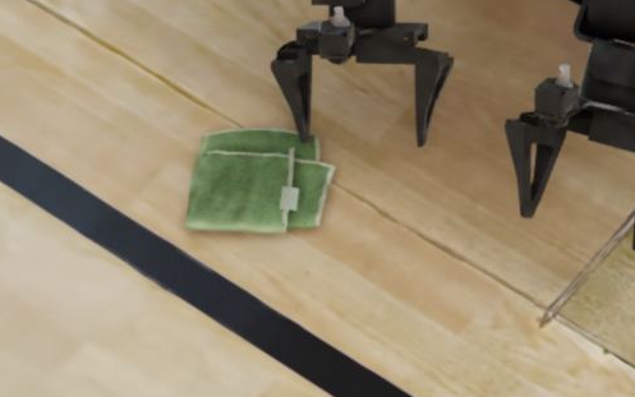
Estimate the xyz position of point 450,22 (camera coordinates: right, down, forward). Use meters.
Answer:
(0.118, -0.157, 2.486)

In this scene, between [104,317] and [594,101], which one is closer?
[594,101]

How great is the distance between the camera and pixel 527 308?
7.543ft

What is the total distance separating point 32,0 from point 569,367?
61.3 centimetres

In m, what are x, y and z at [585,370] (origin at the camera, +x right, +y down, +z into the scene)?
(0.217, 0.139, 2.261)

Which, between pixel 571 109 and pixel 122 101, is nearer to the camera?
pixel 571 109

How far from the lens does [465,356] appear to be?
7.455 ft

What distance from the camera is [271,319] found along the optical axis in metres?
2.30

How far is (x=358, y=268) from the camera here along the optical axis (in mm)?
2328

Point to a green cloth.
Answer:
(233, 176)

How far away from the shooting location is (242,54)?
2.47 metres

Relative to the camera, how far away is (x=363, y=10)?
233.4 cm

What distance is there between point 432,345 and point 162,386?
22.2 cm

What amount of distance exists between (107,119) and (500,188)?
34.8 cm

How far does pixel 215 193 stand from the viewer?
2.37m

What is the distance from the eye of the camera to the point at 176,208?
7.777 feet

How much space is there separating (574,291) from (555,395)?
103mm
